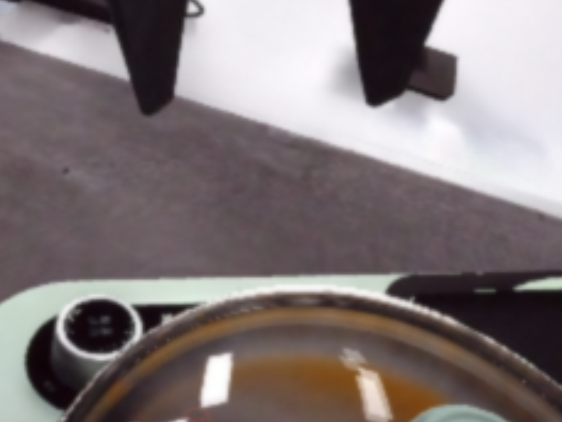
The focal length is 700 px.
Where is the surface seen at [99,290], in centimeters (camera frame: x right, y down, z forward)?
(-7.9, 3.4, 30.2)

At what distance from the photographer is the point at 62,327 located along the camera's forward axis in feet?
0.851

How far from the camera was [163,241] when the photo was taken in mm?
415

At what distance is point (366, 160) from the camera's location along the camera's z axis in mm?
539

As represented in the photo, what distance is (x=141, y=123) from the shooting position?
0.501 m

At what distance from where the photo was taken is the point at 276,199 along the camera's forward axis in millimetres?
473

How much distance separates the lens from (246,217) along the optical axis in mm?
452

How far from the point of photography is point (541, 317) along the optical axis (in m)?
0.378

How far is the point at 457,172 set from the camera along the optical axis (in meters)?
0.554

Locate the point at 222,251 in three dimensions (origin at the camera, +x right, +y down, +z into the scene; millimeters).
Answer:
(-36, 24, 422)

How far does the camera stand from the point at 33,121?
471 mm

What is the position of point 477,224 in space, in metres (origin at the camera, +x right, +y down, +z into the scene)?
(0.140, 0.009, 0.511)
